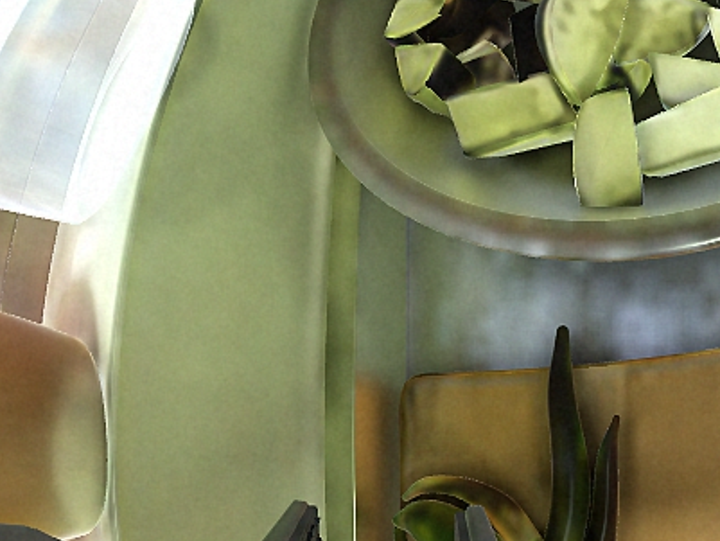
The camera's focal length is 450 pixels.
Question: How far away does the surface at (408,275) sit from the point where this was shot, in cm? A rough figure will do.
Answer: 22 centimeters

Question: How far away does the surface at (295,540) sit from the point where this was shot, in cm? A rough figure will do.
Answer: 8 centimeters

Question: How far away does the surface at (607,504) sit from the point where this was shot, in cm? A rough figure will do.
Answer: 11 centimeters

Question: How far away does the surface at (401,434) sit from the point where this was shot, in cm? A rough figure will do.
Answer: 18 centimeters

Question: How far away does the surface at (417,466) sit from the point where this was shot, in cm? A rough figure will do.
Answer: 17 centimeters

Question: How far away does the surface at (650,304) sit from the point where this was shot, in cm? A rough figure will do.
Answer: 14 centimeters

